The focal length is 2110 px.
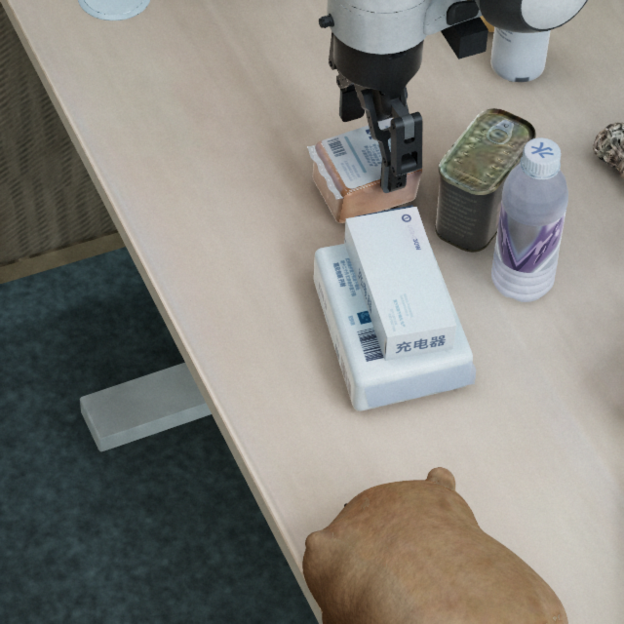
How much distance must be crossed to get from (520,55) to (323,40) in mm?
194

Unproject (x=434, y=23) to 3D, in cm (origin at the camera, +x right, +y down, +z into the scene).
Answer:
(9.9, -23.4, 171.6)

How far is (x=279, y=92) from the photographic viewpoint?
198.5cm

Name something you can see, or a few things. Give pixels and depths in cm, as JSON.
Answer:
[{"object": "white tissue pack", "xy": [401, 378], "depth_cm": 172.9}, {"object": "small white box", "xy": [395, 289], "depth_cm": 173.6}, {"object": "plastic drink bottle", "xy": [539, 234], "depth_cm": 175.6}]

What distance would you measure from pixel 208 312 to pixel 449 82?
1.180 feet

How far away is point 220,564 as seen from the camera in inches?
99.37

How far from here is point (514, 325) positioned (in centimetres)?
181.4

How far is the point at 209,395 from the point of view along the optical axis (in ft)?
5.787

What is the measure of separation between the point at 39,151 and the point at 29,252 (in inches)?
6.99

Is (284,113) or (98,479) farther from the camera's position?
(98,479)

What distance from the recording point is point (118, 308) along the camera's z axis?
2768mm

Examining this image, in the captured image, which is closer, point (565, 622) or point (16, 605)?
point (565, 622)

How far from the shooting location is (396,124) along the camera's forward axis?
1.747 metres

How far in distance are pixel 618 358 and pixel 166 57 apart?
0.534 metres

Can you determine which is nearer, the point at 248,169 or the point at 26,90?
the point at 248,169

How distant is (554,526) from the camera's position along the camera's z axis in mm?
1685

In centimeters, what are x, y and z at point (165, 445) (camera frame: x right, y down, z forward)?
(-18.3, 16.6, 263.2)

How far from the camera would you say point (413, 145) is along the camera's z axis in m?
1.768
